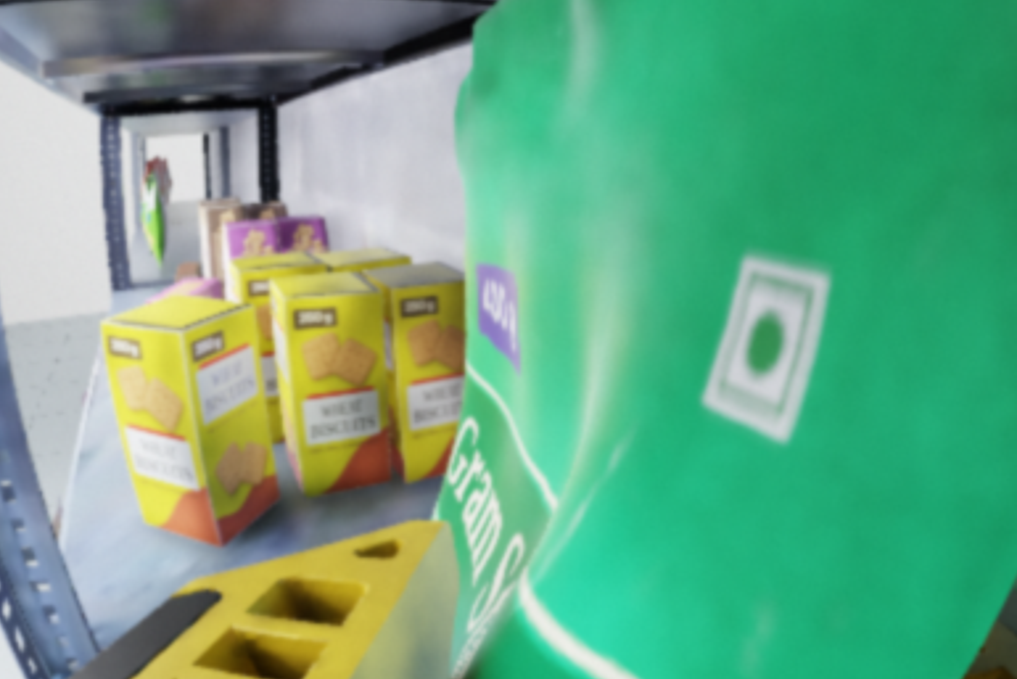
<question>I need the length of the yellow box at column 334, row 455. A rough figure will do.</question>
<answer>18 cm</answer>
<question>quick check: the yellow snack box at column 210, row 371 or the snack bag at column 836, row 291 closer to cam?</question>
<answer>The snack bag</answer>
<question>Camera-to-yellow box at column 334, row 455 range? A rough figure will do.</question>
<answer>50 cm</answer>
